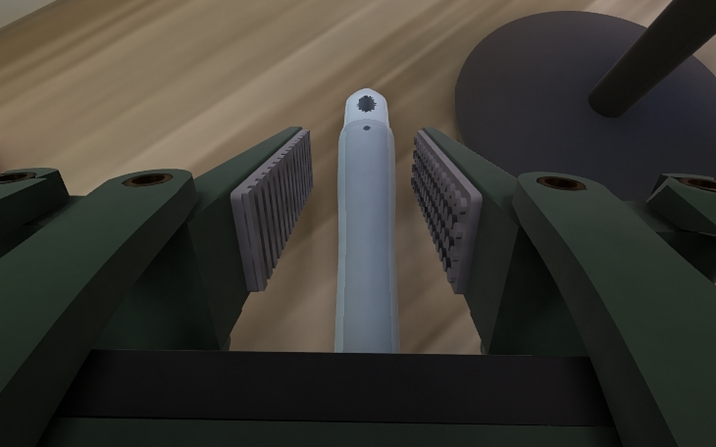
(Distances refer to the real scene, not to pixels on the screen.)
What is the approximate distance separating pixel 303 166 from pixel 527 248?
79 millimetres

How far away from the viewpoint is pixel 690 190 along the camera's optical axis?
41 mm

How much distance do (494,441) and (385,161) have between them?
11.9 cm

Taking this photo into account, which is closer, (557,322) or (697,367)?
(697,367)

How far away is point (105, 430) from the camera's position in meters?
0.018

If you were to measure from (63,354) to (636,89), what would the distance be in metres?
0.185

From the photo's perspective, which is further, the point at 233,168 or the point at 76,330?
the point at 233,168

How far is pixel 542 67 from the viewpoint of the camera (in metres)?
0.159

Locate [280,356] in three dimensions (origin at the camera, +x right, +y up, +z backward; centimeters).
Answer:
(-0.6, -1.0, -2.3)

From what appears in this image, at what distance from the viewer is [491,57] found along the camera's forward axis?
16.6cm

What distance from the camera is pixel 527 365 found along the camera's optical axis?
0.073 ft

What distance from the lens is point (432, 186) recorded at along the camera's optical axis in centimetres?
8.2

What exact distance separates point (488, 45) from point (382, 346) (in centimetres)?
16.5

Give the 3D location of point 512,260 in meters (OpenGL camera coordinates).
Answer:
(0.021, -0.005, -0.044)

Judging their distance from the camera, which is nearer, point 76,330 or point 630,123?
point 76,330

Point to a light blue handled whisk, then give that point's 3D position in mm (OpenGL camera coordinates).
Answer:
(366, 262), at (3, -14, -111)

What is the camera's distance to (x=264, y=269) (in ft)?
0.215

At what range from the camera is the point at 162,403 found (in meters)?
0.020
